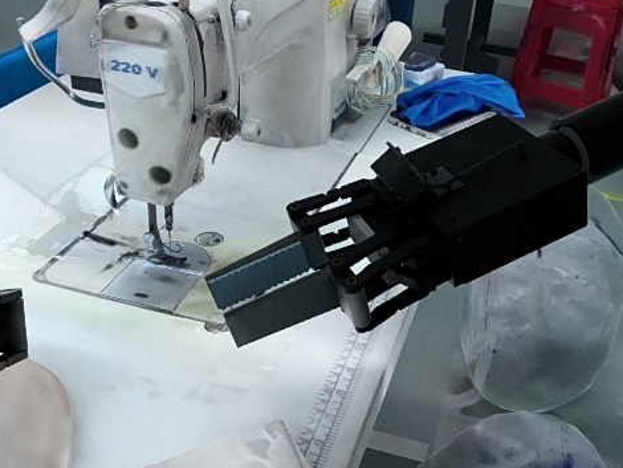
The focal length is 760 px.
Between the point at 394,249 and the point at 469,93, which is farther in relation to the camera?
the point at 469,93

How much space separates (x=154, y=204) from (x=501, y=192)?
1.049 ft

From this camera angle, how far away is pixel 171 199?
620mm

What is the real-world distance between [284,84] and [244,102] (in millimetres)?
56

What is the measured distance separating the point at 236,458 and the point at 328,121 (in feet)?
1.747

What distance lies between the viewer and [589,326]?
140.0 cm

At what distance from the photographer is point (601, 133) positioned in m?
0.461

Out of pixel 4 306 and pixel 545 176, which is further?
pixel 545 176

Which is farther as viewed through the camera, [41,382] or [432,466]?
[432,466]

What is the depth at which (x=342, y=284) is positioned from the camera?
0.407 m

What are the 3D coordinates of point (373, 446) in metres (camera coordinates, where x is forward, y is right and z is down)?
(1.419, 0.117, 0.402)

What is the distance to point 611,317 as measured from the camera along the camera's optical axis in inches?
56.21

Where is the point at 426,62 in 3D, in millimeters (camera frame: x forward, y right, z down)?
(1086, 163, -242)

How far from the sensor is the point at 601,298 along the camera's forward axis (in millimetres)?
1381

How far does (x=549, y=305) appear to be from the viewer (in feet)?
4.569

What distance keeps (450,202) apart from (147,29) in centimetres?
25.3

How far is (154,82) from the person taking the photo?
22.04 inches
